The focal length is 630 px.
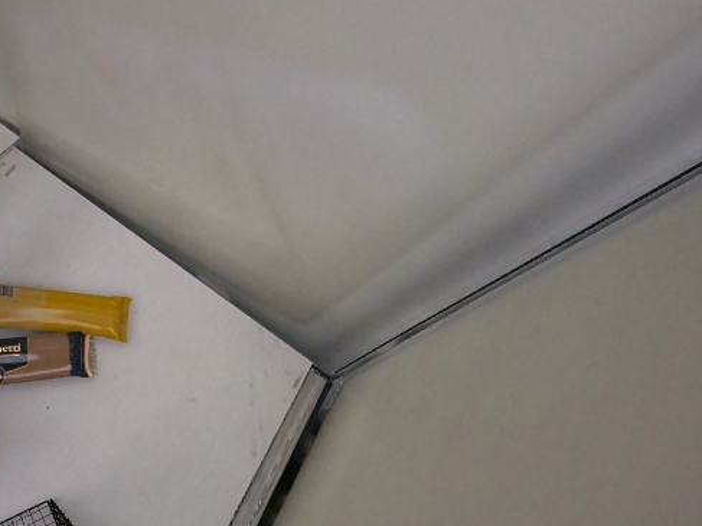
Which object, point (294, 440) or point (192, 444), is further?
point (294, 440)

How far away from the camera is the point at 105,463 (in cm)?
98.0

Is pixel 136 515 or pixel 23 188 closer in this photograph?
pixel 136 515

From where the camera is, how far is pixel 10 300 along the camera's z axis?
3.201 feet

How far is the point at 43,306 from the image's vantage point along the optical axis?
99.8 cm

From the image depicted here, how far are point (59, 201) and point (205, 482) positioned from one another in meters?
0.57

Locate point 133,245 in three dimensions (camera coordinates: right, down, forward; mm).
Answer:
(-413, -33, 1164)

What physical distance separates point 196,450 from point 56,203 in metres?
0.52

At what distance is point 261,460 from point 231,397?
12.5cm

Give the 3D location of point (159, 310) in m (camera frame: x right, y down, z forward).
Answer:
(-0.355, 0.088, 1.136)

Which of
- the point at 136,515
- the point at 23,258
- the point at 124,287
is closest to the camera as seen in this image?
the point at 136,515

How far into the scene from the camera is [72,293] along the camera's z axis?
1.04 metres

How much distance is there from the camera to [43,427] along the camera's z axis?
0.95m

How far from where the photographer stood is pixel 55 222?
1.10 m

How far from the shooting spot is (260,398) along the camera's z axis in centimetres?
116.6

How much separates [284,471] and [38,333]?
0.52 m

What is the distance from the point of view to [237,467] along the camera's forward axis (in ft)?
3.57
